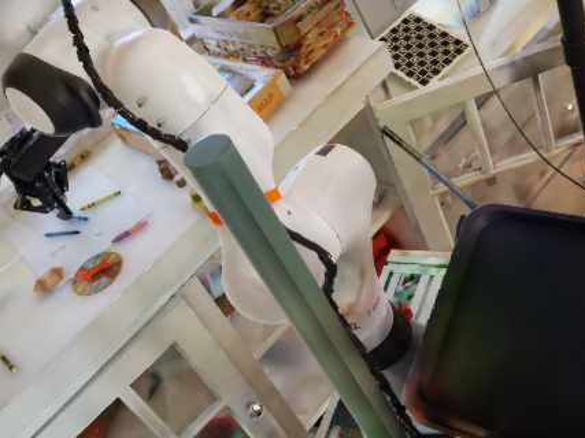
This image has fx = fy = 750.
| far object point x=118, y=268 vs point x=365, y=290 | Point x=118, y=268. |
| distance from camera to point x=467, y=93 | 1.48 m. |
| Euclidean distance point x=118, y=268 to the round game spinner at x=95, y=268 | 0.04 m. |
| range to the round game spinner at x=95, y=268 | 1.28 m. |
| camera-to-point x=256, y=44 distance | 1.46 m. |
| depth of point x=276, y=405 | 1.60 m. |
